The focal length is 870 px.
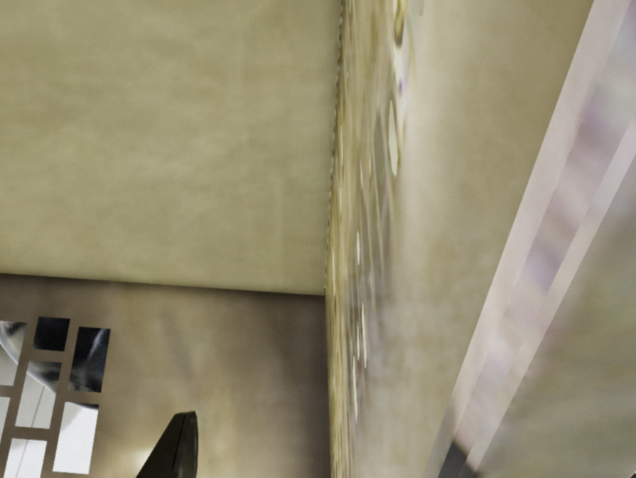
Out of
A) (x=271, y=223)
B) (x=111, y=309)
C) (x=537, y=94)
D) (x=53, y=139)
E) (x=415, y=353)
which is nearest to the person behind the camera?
(x=537, y=94)

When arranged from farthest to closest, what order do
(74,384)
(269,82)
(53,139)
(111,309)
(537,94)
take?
(74,384), (111,309), (53,139), (269,82), (537,94)

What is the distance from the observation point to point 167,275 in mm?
324

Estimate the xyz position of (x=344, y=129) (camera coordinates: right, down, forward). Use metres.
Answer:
(0.006, -0.027, 0.212)

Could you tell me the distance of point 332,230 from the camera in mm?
270

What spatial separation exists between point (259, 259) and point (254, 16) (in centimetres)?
11.5

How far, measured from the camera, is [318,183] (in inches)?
10.63

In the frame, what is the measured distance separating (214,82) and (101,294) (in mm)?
125

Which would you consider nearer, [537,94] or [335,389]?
[537,94]

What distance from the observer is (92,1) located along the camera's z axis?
0.699ft

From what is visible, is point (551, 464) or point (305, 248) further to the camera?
point (305, 248)

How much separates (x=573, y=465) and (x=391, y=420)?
54 mm

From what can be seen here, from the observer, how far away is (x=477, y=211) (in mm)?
66

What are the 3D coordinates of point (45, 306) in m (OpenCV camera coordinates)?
(-0.102, 0.025, 0.325)

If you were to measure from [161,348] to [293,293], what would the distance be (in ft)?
0.17

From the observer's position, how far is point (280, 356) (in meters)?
0.32

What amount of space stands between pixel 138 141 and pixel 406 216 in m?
0.17

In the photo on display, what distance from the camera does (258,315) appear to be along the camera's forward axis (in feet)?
1.07

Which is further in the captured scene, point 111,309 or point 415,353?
point 111,309

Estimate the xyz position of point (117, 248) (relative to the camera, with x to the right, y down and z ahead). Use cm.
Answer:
(-7.2, 0.3, 31.0)

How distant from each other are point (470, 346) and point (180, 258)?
0.837ft

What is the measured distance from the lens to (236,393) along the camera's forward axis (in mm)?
311

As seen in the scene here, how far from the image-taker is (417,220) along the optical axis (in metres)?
0.10
